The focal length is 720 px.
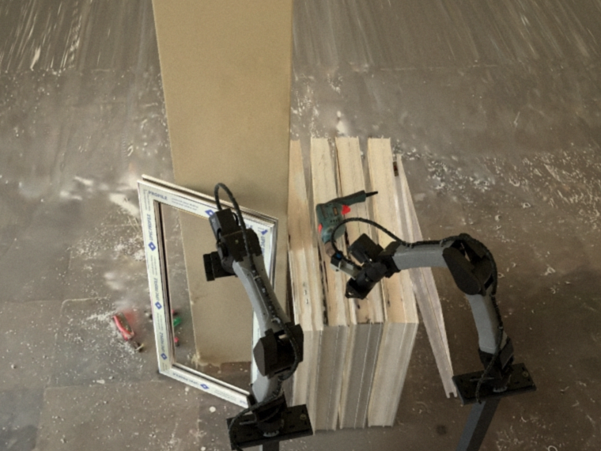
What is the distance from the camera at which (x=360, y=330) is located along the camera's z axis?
211.5cm

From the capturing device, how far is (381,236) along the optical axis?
233.9 centimetres

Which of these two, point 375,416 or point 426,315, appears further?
point 375,416

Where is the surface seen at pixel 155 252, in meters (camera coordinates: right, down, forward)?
(-0.447, 0.084, 2.226)

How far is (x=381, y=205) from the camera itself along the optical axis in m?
2.45

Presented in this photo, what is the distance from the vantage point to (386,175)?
100.52 inches

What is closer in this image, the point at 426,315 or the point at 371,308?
the point at 371,308

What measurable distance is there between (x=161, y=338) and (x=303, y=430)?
0.84 metres

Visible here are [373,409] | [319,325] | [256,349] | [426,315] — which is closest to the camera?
[256,349]

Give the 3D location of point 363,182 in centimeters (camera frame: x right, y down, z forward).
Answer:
(21.9, -15.0, 251.7)

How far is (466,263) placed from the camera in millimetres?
1722

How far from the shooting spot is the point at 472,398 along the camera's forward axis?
1915 mm

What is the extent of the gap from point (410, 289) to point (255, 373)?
60.4 centimetres

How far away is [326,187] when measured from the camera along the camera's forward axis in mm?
2498

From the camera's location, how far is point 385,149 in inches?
104.50

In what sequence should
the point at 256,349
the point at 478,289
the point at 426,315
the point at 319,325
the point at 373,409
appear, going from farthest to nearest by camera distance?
1. the point at 373,409
2. the point at 426,315
3. the point at 319,325
4. the point at 478,289
5. the point at 256,349

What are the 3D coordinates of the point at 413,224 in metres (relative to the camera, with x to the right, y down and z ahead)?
(0.393, -0.004, 2.518)

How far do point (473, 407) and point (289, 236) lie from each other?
0.76 metres

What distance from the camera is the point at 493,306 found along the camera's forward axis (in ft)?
5.85

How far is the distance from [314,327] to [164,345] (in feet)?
2.26

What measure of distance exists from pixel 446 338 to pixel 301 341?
137.7 centimetres

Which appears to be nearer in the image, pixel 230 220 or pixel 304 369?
pixel 230 220

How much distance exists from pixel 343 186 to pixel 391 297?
0.50 metres
